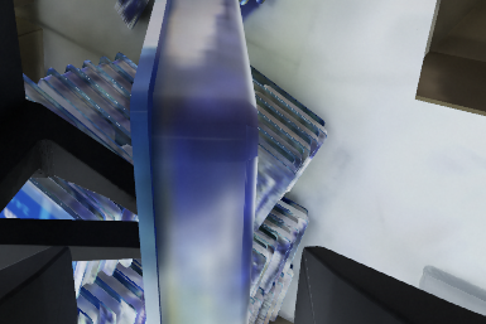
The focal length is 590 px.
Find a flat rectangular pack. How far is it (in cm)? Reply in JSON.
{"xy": [210, 129], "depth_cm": 6.5}
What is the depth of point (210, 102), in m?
0.067
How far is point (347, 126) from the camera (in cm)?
46.1
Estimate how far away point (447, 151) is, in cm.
42.4
